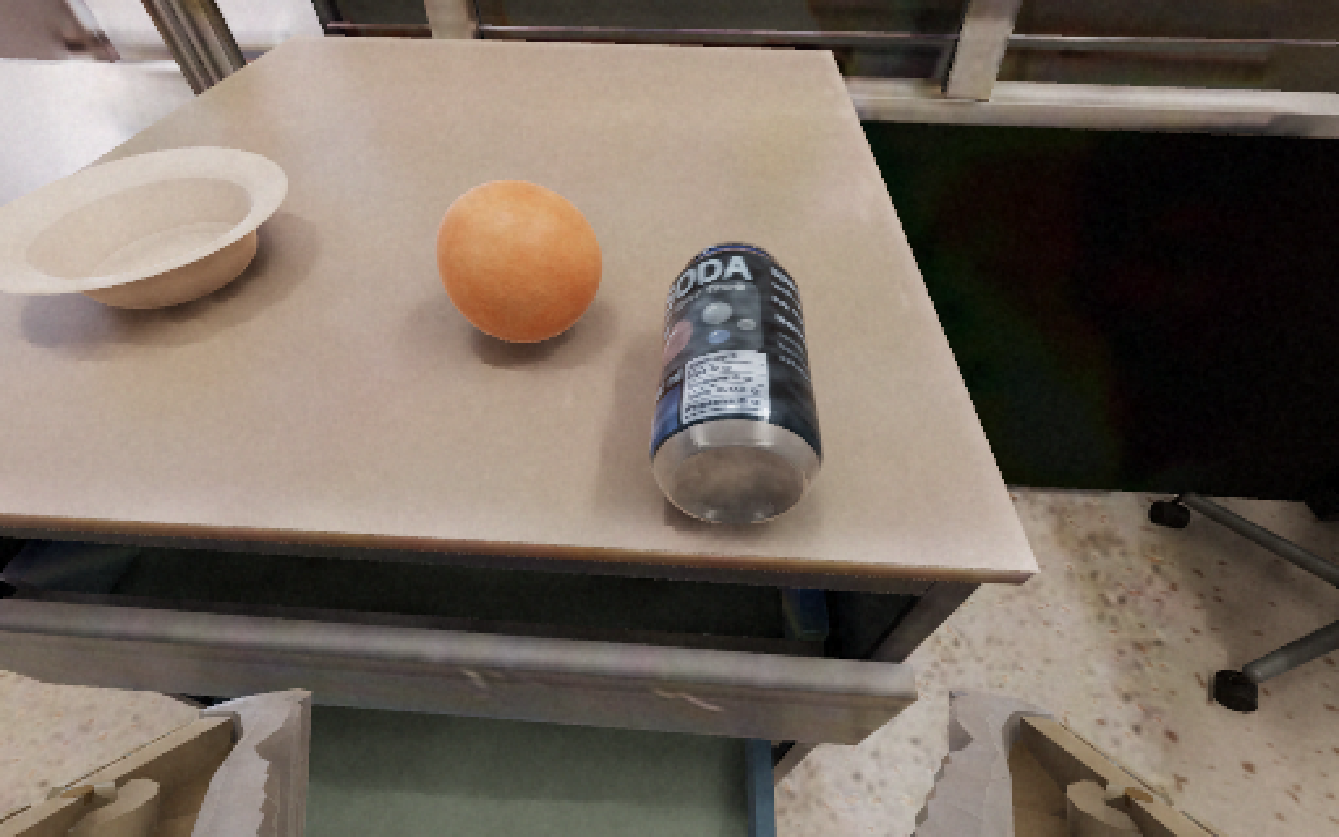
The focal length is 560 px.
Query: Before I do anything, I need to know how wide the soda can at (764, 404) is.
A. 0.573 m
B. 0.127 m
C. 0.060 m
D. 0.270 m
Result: C
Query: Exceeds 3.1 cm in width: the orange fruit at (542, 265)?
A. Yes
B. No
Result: A
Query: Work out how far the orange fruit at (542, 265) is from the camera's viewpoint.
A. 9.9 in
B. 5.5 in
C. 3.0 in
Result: A
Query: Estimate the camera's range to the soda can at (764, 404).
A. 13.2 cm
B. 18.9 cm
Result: B
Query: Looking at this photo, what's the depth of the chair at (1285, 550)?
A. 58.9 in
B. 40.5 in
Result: B
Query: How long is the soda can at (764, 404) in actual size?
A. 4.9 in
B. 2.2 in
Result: A
